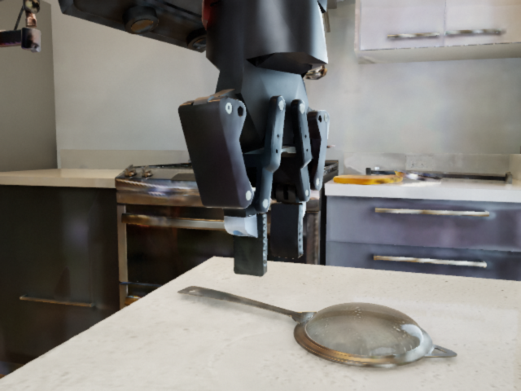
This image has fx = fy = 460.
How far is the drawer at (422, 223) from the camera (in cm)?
148.8
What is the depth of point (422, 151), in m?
2.033
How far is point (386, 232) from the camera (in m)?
1.489
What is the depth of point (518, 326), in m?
0.283
